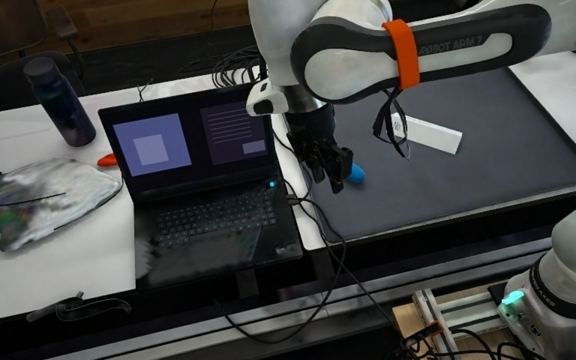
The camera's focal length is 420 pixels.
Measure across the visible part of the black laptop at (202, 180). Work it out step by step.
Physical size ≈ 44.2 cm
Edges: (184, 93), (223, 275)
Apparent size = sqrt((223 - 184)^2 + (275 - 93)^2) = 186 px
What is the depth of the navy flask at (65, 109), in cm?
114.2
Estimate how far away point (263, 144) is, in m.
1.105
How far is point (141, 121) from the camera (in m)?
0.998
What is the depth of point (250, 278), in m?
1.780
